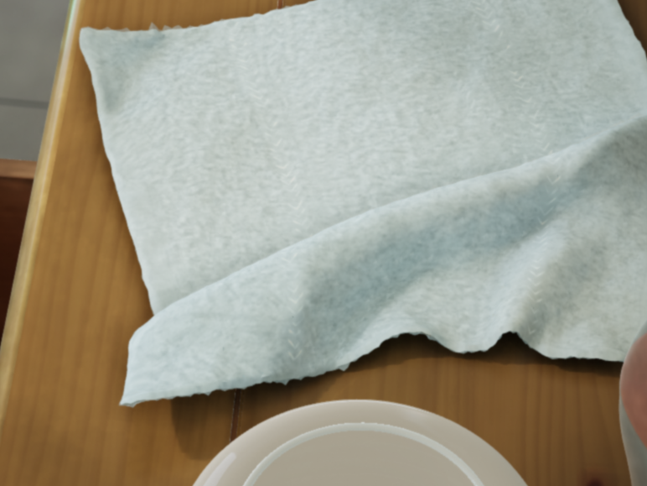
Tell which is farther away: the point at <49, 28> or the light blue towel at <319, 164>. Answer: the point at <49, 28>
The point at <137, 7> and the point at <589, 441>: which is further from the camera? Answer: the point at <137, 7>
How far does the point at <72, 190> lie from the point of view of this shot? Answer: about 83.7 centimetres
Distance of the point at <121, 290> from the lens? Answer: about 80.7 centimetres
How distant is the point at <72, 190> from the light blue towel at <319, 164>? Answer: about 9.4 centimetres
